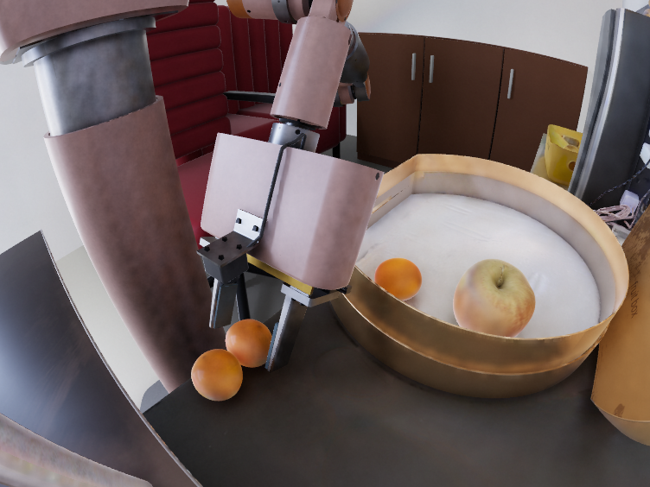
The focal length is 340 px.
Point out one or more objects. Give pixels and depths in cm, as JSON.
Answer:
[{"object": "apple", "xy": [506, 300], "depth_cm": 24.4}, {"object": "orange mandarin", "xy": [250, 344], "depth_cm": 26.7}]

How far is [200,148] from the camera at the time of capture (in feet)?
3.94

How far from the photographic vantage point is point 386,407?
252 millimetres

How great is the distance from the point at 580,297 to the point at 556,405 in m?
0.14

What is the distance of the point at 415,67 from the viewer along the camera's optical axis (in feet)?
5.66

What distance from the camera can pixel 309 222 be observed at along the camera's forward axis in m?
0.21

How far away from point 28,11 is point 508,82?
6.139ft

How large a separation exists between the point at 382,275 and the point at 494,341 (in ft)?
0.43

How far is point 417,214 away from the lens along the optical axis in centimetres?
46.6

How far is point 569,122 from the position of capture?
4.408 feet

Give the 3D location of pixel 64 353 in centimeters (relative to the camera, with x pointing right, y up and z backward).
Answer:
(-14.5, -6.2, -14.4)

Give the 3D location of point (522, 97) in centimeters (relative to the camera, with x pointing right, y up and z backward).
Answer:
(101.9, 75.2, -144.4)

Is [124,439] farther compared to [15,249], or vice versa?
[15,249]

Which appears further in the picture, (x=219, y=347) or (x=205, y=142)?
(x=205, y=142)

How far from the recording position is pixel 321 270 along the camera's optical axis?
0.21 m

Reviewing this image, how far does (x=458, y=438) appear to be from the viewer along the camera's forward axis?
0.22m

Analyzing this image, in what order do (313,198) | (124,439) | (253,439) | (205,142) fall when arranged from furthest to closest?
(205,142), (253,439), (313,198), (124,439)

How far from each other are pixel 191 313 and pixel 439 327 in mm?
418
